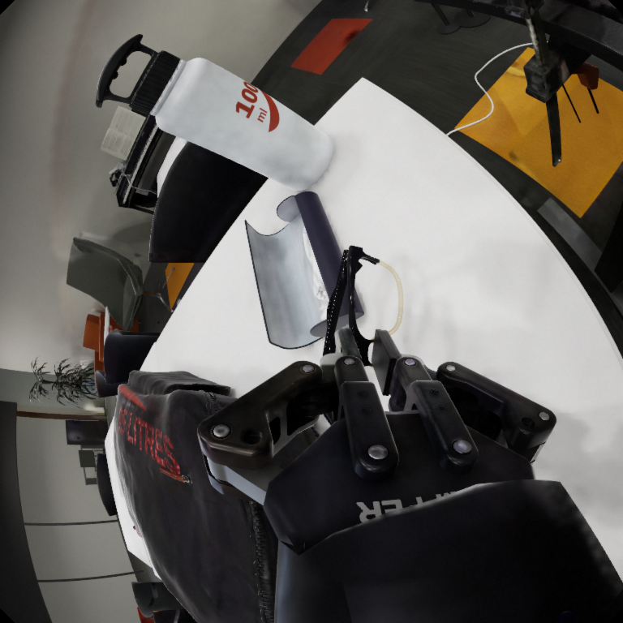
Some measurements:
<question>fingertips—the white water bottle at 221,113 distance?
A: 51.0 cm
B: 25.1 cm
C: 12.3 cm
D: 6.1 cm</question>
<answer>B</answer>
